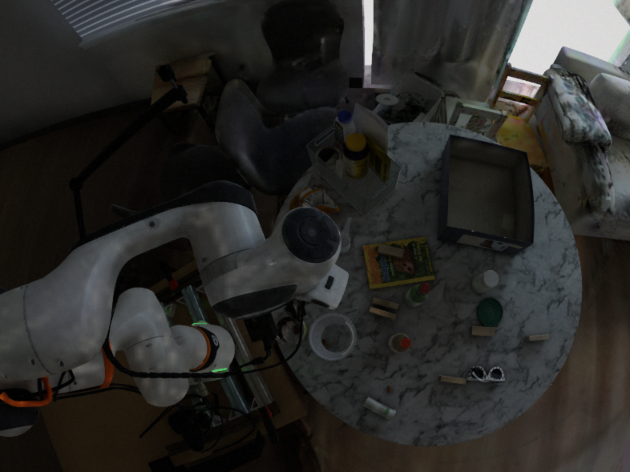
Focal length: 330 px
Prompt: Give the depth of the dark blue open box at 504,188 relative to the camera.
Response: 949 mm

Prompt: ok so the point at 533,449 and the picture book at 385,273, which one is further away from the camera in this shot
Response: the point at 533,449

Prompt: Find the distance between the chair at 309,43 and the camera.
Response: 1565 mm

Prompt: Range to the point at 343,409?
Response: 806 mm

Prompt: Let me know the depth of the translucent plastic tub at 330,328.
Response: 883 mm

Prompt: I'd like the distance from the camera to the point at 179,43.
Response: 1717 mm

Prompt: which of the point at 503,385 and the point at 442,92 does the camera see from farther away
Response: the point at 442,92

